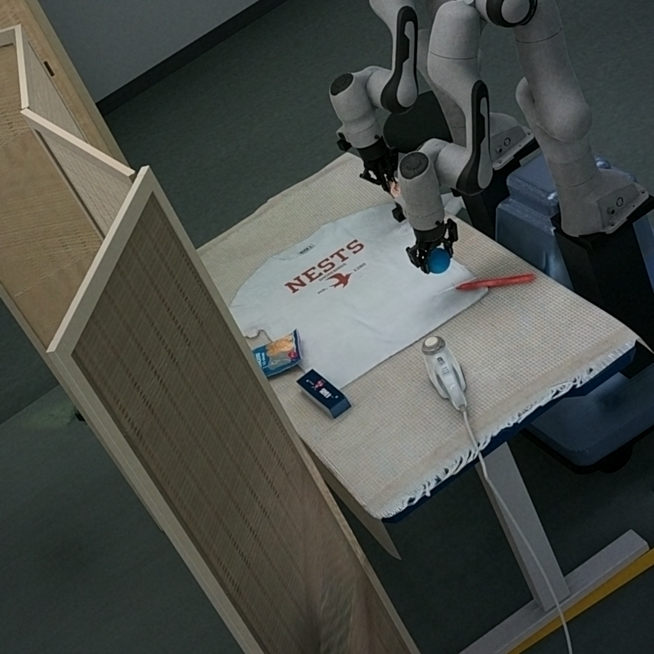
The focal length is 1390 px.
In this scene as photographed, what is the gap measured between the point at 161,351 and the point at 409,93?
4.456 feet

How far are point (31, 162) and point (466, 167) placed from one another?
1.09 meters

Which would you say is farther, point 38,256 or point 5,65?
point 38,256

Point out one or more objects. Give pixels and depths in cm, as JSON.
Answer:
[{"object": "white handheld appliance", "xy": [445, 384], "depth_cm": 305.2}, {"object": "red candle", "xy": [473, 284], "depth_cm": 340.8}, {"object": "dark blue box", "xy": [331, 394], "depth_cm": 325.3}, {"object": "power cord", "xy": [570, 651], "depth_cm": 330.6}, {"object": "blue snack bag", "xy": [287, 357], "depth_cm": 341.8}]

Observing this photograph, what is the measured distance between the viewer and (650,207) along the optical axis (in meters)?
3.39

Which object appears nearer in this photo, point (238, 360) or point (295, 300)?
point (238, 360)

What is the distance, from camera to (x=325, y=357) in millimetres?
3428

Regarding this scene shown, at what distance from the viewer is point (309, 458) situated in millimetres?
2779

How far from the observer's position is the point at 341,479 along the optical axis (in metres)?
3.07

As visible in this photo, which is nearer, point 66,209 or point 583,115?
point 583,115

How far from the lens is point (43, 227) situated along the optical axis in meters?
3.58

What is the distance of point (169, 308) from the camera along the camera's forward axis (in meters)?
2.37

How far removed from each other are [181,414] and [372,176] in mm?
1800

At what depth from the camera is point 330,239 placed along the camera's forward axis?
12.570 feet

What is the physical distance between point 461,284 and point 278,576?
1101 millimetres

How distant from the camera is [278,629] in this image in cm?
255.2

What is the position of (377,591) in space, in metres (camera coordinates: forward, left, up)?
(2.986, -0.109, -0.567)

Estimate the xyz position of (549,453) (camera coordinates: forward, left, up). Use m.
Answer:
(3.826, -0.609, -0.348)
